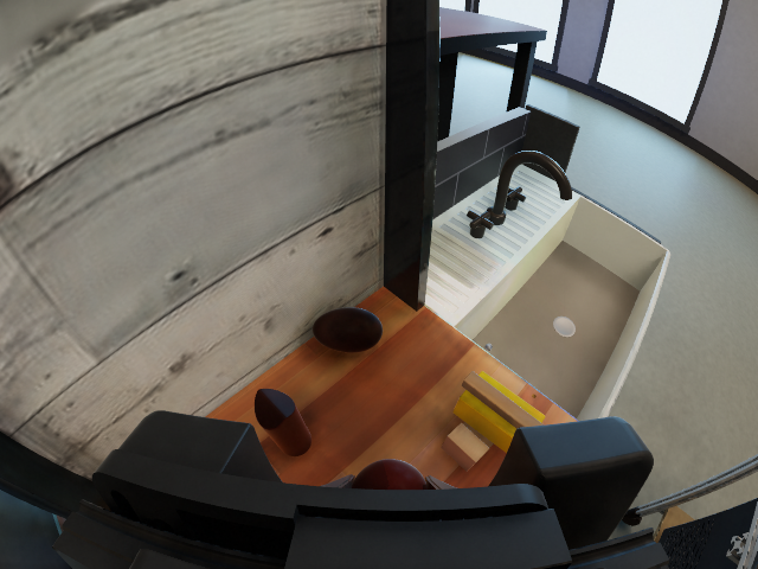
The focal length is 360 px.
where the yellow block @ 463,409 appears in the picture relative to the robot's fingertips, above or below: Above.
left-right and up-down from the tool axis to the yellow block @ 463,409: Right: 5 centimeters and down: 4 centimeters.
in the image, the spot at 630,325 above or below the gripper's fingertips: Above.
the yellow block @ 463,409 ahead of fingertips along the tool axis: 10 centimeters.
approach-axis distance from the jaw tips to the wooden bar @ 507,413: 8 centimeters.
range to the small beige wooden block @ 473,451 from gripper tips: 11 centimeters.
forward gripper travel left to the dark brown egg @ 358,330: 15 centimeters.
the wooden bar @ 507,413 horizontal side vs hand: Right.
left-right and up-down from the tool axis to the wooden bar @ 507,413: Right: 8 centimeters and down: 3 centimeters.
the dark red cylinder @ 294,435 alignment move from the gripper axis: Left: 6 centimeters and down: 4 centimeters.
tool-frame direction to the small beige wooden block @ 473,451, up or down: Down.
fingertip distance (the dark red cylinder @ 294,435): 10 centimeters.
